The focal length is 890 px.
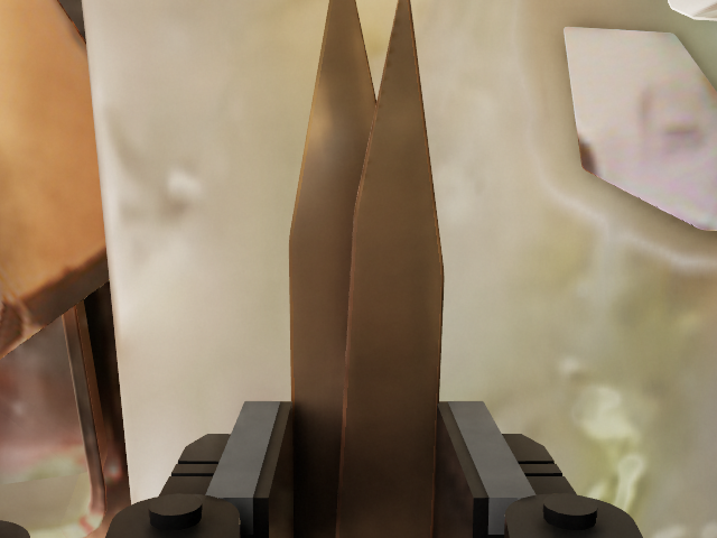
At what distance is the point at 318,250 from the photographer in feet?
0.40

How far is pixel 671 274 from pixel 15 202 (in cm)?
52.2

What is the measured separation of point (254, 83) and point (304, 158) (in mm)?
181

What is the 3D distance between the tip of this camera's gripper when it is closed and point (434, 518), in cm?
1.2

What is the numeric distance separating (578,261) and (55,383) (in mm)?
770

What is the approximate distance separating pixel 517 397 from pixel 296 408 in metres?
0.19

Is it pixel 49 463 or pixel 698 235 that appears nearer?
pixel 698 235

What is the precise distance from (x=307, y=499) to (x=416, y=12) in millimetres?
201

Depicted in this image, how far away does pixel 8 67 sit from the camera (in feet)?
2.14

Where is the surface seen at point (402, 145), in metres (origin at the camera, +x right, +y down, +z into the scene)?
(0.006, -0.016, 0.117)

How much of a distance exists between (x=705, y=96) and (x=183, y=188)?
6.81 inches

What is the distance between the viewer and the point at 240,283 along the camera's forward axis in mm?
302

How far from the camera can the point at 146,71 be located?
294 millimetres

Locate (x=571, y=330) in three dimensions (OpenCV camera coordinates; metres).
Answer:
(0.072, 0.021, 0.300)

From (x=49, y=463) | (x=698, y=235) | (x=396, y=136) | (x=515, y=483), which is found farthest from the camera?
(x=49, y=463)

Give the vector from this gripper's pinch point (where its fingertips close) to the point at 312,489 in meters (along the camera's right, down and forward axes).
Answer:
(-0.007, 0.002, 0.005)

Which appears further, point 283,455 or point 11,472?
point 11,472

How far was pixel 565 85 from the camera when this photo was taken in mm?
290

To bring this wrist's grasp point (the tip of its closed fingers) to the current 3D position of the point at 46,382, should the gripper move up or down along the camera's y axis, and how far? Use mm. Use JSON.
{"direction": "down", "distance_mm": 92}

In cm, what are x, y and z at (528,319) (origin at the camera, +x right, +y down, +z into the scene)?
(5.7, 1.7, 30.0)

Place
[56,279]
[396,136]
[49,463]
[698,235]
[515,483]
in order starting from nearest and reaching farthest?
[515,483]
[396,136]
[698,235]
[56,279]
[49,463]

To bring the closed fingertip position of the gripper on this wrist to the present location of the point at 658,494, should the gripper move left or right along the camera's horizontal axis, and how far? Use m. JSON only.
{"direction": "right", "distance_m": 0.102}

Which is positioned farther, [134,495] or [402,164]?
[134,495]

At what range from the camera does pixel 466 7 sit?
0.944 ft

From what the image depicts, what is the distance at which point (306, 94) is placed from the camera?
0.29 meters

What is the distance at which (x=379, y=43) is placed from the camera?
0.951 feet

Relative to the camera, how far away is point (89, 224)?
66.4 centimetres
